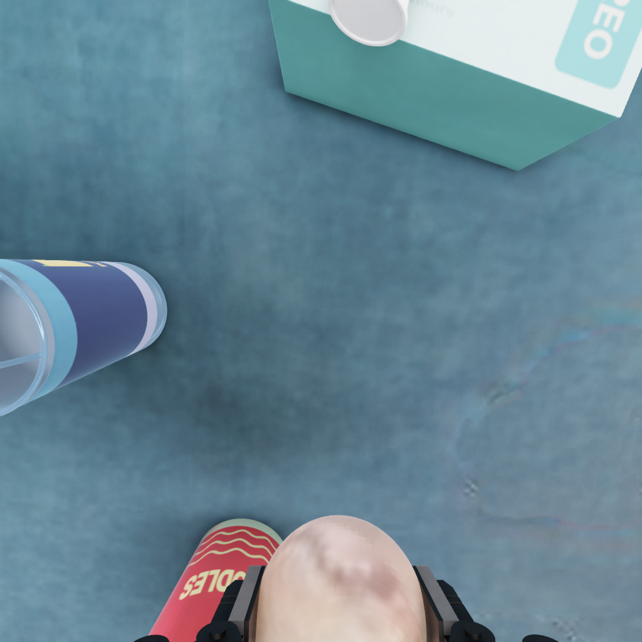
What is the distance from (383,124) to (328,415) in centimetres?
20.8

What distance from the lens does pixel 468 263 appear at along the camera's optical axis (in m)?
0.260

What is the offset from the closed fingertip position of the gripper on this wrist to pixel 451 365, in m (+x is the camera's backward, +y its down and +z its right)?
(-0.123, -0.077, 0.089)

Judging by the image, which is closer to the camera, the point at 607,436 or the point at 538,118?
the point at 538,118

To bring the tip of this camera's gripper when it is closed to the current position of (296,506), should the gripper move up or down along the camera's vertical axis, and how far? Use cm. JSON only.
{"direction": "down", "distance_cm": 3.6}

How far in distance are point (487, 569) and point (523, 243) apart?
25.6 cm

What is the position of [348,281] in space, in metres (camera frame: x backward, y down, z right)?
(-0.262, -0.028, 0.020)

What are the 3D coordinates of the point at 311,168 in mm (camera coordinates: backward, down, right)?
(-251, -104, -7)

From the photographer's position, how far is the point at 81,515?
287 millimetres

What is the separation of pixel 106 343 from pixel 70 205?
0.129 m

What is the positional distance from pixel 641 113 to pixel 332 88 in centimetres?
20.9

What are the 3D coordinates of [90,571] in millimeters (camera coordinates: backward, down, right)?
(-294, 200, -184)

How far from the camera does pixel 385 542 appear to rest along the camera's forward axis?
0.137m

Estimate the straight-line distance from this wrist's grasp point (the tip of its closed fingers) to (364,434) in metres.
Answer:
0.135

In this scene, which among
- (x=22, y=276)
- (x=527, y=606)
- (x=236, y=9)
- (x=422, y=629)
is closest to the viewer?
(x=422, y=629)

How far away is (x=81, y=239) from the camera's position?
0.257m

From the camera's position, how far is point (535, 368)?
27.1 centimetres

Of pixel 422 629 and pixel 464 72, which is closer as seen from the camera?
pixel 422 629

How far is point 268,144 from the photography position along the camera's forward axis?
0.249 metres

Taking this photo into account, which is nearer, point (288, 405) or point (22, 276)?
point (22, 276)

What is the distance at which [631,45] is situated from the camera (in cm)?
15.7

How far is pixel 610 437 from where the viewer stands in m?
0.279

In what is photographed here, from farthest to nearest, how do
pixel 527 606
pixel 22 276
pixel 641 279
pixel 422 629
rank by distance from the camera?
pixel 527 606 > pixel 641 279 > pixel 22 276 > pixel 422 629

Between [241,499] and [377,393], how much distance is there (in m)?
0.134

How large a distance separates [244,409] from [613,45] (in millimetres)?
285

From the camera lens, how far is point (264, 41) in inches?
9.43

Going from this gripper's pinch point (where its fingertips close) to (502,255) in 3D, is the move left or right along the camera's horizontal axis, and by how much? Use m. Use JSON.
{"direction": "right", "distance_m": 0.121}
